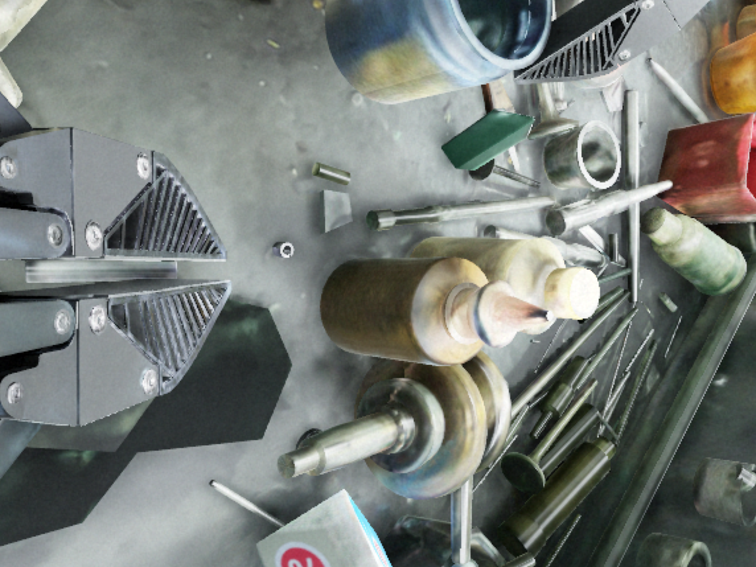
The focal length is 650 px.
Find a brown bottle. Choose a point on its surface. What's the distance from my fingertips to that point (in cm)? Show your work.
Where the fingertips would meet: at (183, 269), depth ≈ 19.2 cm
Brown bottle: at (379, 323), depth ≈ 33.3 cm
Ahead = object depth - fingertip depth = 33.3 - 19.2 = 14.1 cm
Right of the fingertips ≈ 4.3 cm
Down from the fingertips ≈ 2.4 cm
Distance = √(ahead² + right² + down²) = √(14.1² + 4.3² + 2.4²) = 14.9 cm
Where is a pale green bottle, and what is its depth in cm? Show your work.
Pixel: (680, 246)
Opposite edges: (675, 269), (708, 230)
Size in pixels = √((708 - 675)² + (269 - 230)²) = 51 px
True size ≈ 4.8 cm
Depth = focal length × true size / size in pixels = 650 × 4.8 / 51 = 61.2 cm
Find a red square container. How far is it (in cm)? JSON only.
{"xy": [739, 159], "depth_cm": 58.1}
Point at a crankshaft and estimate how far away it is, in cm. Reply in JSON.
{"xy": [427, 413], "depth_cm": 35.3}
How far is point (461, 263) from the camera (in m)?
0.332
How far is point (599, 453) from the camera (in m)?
0.521
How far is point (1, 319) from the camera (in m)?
0.102
